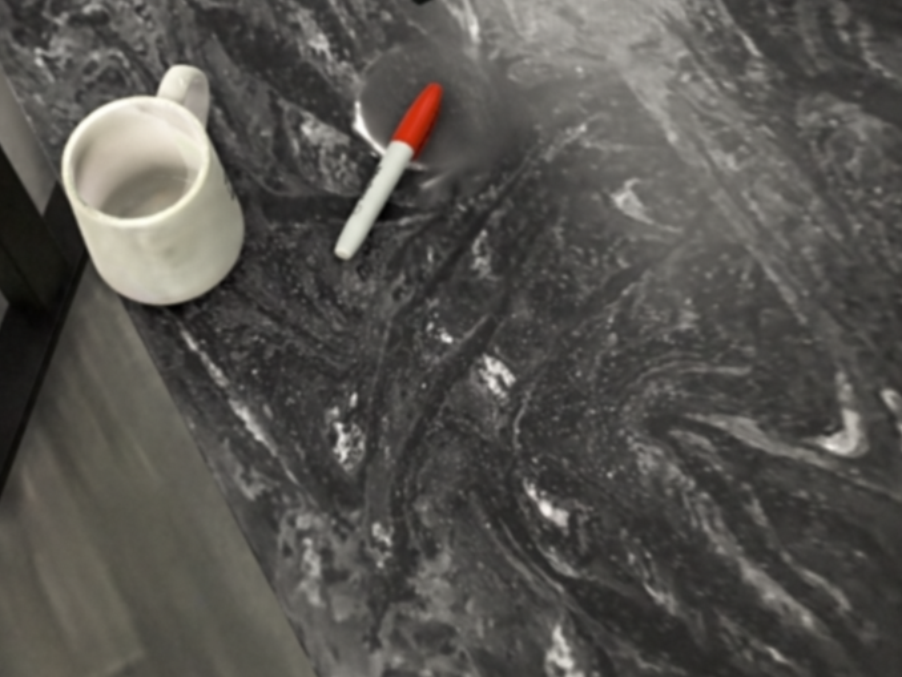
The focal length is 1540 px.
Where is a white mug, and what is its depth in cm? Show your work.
Pixel: (125, 157)
Edges: (127, 98), (180, 301)
Span in pixels = √((180 - 127)² + (301 - 98)²) = 210 px
Actual span ≈ 13.2 cm
Depth = focal length × actual span / span in pixels = 1540 × 13.2 / 210 = 96.8 cm
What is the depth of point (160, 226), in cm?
90.0
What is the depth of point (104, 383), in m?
2.017
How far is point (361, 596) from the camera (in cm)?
90.3
